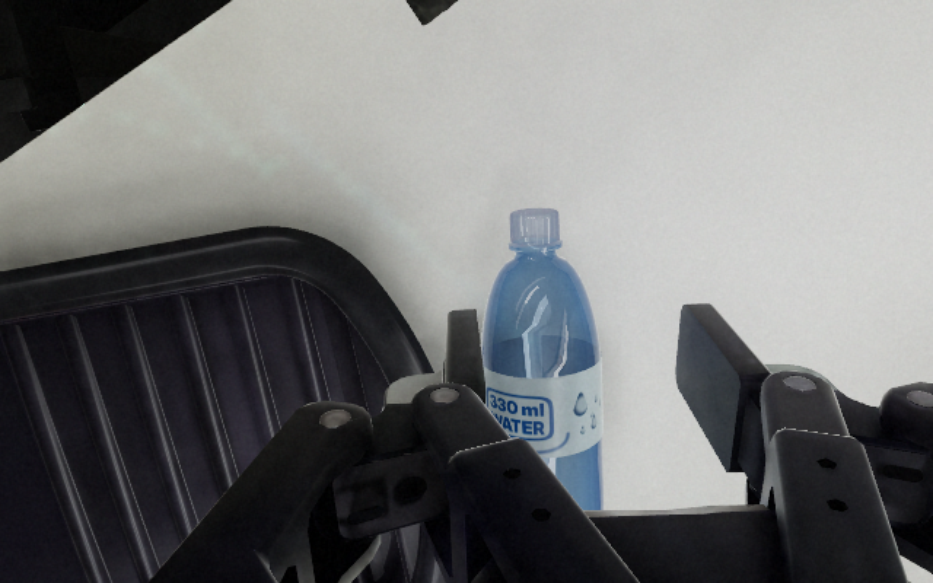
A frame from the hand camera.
Which way should you move, and how far in each direction, so you point directly at point (407,76)? -> 4.1 cm to the left, 5.3 cm up
What's the remaining forward stroke to point (920,357)? -> about 5.5 cm
What movement along the gripper's own three axes takes its tips to point (312,212)? -> 7.1 cm to the left, 1.4 cm up, 6.1 cm forward
Up or down, going by the wrist camera, to point the end effector at point (920,357)? -> down
Should the end effector go left or right so it's aligned with point (920,357)? -> right
